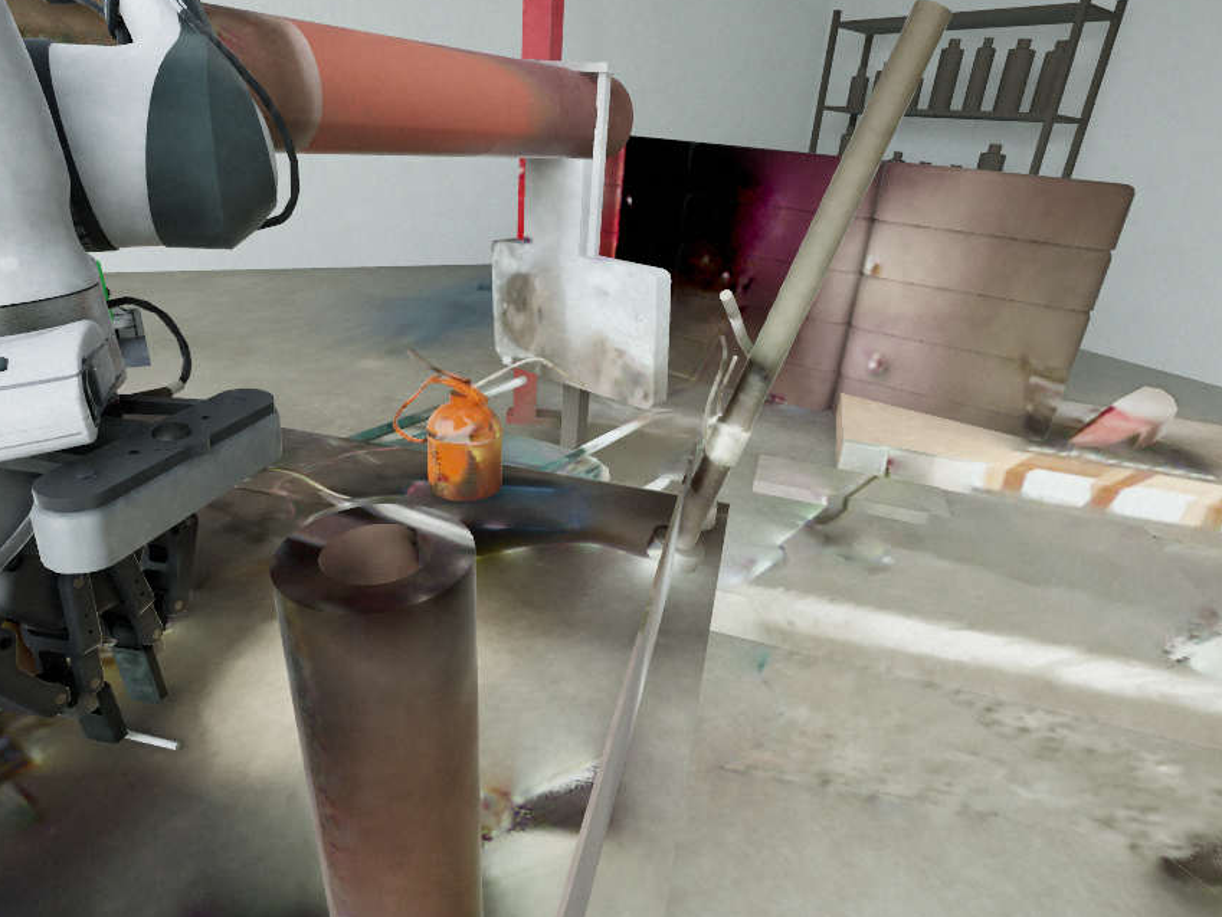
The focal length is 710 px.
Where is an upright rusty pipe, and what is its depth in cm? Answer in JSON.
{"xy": [367, 752], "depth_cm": 19.5}
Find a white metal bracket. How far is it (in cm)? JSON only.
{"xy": [621, 330], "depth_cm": 117.4}
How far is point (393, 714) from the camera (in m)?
0.19
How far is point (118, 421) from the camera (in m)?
0.31
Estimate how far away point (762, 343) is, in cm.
52.4
